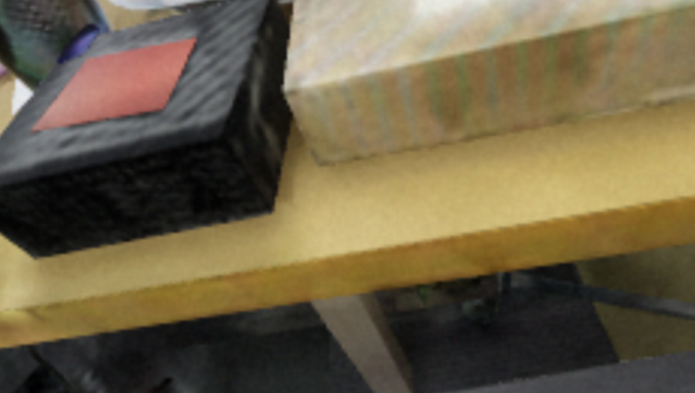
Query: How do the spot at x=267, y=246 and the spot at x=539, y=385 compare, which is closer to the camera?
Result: Looks like the spot at x=539, y=385.
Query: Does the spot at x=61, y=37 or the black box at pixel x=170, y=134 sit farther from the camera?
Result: Looks like the spot at x=61, y=37.
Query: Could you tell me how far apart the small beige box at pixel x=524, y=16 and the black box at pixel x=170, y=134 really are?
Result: Roughly 13.2 centimeters.
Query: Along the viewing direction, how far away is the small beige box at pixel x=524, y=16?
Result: Roughly 15.5 centimeters from the viewpoint.
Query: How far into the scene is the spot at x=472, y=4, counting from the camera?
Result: Approximately 16.8 centimeters.
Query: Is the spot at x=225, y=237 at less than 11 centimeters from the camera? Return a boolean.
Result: False
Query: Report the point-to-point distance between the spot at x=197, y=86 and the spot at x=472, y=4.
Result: Around 11.2 centimeters, point to point.
